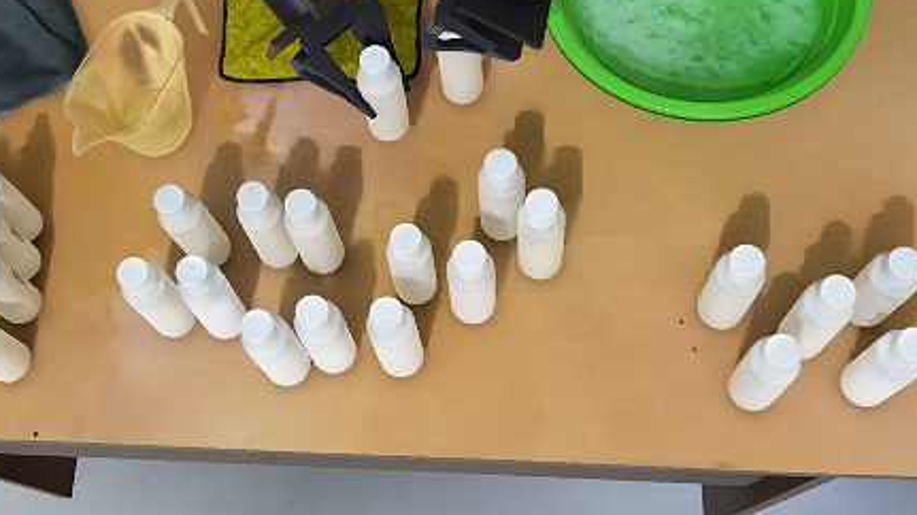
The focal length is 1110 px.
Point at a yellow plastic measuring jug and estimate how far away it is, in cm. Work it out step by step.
Position in the image: (141, 94)
Edges: (81, 65), (186, 83)
Size in the image = √((186 − 81)² + (83 − 65)²) = 107 px
Physical size ≈ 10.0 cm
Depth = focal length × physical size ÷ size in the image = 1110 × 10.0 ÷ 107 = 103.7 cm
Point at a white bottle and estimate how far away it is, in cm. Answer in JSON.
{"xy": [190, 222], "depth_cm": 90.4}
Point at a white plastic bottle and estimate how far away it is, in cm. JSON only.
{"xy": [411, 279], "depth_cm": 89.6}
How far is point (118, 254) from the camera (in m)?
1.01
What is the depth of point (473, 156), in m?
1.02
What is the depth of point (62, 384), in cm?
96.8
